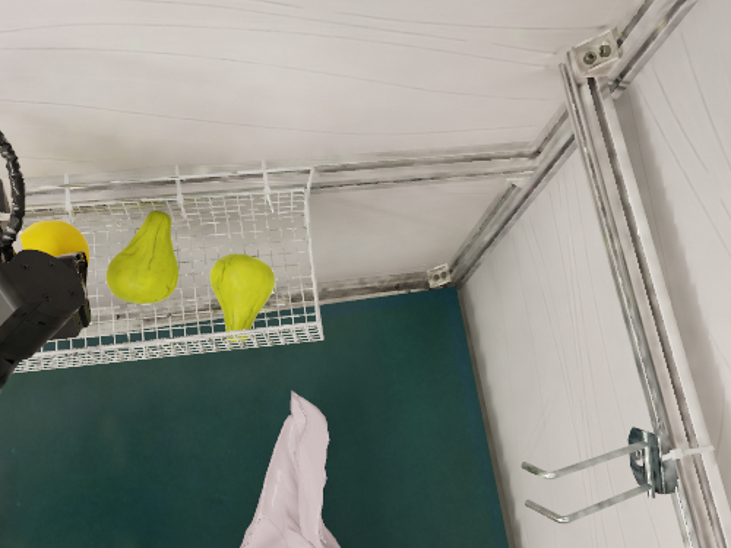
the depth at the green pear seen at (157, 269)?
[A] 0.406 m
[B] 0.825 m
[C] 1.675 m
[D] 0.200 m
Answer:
[B] 0.825 m
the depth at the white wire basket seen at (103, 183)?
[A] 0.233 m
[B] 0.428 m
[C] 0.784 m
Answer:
[C] 0.784 m
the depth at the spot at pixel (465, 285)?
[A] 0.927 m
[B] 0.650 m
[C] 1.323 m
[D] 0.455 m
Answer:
[C] 1.323 m
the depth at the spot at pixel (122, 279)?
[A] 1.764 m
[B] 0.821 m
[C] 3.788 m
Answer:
[B] 0.821 m
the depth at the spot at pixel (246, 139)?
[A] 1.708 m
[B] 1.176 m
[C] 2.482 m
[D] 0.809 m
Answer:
[D] 0.809 m
